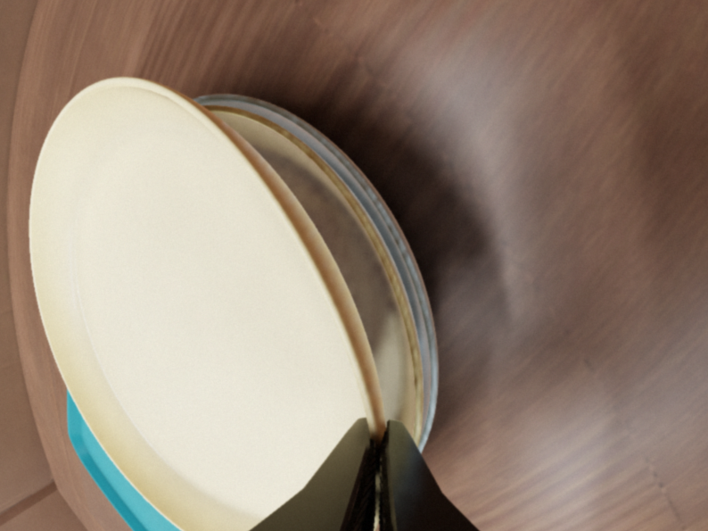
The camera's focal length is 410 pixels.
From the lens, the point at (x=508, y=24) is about 99 millimetres away.
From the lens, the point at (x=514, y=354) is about 124 millimetres away.
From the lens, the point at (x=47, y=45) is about 249 millimetres away.
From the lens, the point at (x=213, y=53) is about 156 millimetres away.
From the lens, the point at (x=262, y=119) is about 115 millimetres away.
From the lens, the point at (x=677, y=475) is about 101 millimetres away.
